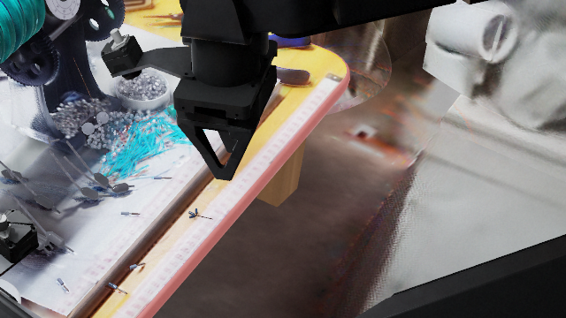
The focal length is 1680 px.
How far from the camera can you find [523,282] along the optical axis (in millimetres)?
787

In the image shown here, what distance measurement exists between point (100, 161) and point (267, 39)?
0.721ft

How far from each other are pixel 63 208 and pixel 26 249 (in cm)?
28.0

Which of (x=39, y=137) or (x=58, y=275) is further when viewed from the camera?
(x=39, y=137)

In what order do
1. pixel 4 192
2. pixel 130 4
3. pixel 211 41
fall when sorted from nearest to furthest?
pixel 211 41, pixel 4 192, pixel 130 4

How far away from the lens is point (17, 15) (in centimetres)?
135.1

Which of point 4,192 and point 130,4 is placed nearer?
point 4,192

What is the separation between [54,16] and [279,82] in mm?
249

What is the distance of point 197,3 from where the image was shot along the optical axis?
1318 millimetres

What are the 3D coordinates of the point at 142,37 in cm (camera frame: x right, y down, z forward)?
(-13.8, -12.0, 165.1)

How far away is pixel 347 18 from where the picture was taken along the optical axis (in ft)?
4.344

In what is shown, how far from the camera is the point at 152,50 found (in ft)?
4.640

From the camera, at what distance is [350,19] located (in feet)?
4.349

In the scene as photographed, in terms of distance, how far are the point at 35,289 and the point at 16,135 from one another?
204mm

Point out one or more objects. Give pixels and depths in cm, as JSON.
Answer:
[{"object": "bead tin", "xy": [138, 105], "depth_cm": 154.9}]

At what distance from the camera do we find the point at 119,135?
1525 mm

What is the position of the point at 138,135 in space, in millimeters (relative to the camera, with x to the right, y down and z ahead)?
(-131, -21, 1525)

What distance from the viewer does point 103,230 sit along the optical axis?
1422 mm
